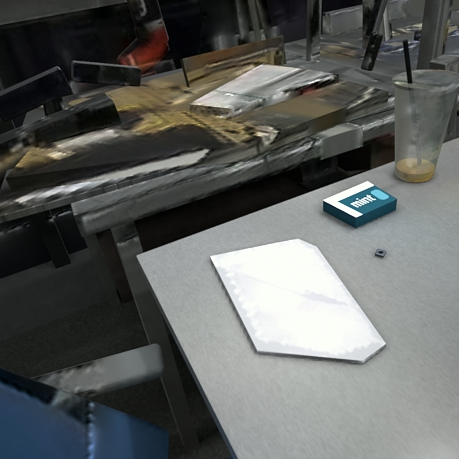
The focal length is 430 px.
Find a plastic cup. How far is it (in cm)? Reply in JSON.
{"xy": [420, 145], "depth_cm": 67.4}
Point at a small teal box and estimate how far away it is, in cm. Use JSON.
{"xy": [343, 208], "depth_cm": 64.4}
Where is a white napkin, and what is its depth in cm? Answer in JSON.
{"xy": [260, 279], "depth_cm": 55.6}
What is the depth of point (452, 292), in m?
0.505
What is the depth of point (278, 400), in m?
0.414
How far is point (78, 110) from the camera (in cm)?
88.9
